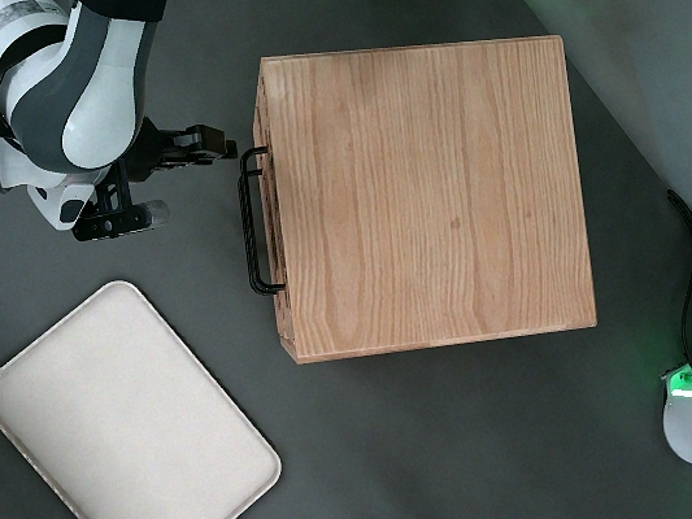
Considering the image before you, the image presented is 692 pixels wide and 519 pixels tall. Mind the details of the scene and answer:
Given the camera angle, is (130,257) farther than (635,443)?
No

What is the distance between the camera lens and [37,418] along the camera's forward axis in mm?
1150

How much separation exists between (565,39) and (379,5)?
302 millimetres

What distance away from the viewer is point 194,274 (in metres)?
1.20

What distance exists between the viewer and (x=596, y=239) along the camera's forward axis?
131.3 cm

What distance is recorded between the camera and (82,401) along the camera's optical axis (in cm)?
116.2

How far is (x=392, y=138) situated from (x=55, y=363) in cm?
59.8

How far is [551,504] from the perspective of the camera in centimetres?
128.3

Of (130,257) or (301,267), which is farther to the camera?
(130,257)

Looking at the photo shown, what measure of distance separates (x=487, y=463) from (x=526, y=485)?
7.3 centimetres

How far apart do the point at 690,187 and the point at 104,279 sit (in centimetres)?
90.7

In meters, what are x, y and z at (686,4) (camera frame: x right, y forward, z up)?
(0.436, 1.052, 0.327)

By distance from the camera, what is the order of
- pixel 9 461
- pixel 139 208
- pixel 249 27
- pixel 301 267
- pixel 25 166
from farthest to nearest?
1. pixel 249 27
2. pixel 9 461
3. pixel 301 267
4. pixel 139 208
5. pixel 25 166

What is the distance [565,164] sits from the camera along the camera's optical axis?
93.4 centimetres

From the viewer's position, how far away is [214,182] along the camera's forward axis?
1.21m

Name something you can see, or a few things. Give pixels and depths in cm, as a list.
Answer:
- black cable [680, 203]: 132.5 cm
- wooden drawer cabinet [432, 232]: 91.0 cm
- off-white tray [166, 448]: 118.0 cm

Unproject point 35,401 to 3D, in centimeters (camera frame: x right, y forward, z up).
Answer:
(-43.8, 115.1, -20.0)

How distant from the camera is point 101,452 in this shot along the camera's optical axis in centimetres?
116.4
